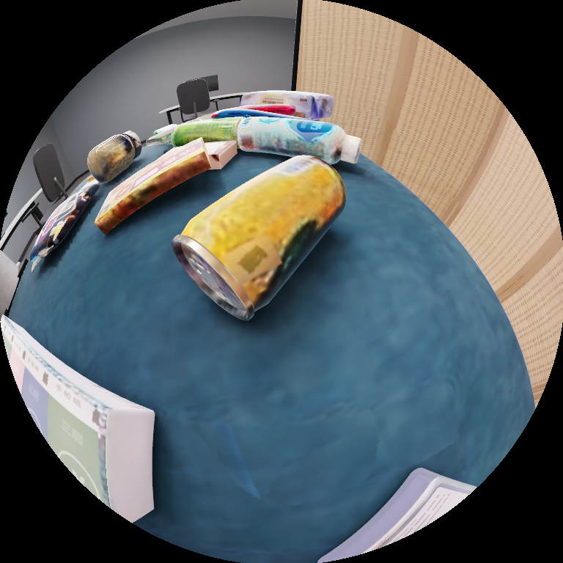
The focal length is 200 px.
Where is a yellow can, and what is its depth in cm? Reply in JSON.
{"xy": [259, 215], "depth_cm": 7.9}
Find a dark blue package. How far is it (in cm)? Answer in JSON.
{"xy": [81, 199], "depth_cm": 18.2}
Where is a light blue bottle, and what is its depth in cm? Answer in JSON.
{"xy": [287, 142], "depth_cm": 21.4}
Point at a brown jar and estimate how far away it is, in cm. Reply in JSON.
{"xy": [107, 153], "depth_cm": 20.4}
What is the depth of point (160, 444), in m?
0.069
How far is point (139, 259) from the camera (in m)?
0.140
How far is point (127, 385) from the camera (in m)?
0.085
